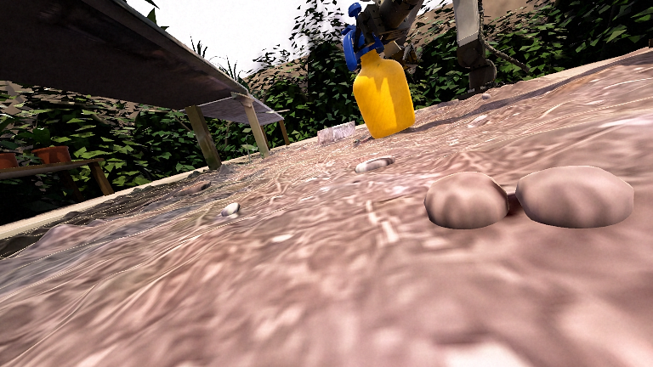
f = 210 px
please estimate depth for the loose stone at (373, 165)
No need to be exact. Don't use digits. Twenty-three centimetres
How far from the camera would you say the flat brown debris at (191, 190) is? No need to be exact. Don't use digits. Forty-five centimetres
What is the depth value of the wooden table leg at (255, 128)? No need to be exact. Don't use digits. One hundred twenty-three centimetres
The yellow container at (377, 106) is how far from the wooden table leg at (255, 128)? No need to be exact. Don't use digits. Ninety-one centimetres
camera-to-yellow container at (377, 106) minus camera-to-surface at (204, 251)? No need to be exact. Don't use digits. Thirty-eight centimetres
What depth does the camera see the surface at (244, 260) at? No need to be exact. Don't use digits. Twelve centimetres
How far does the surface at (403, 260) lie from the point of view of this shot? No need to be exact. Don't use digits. Seven centimetres
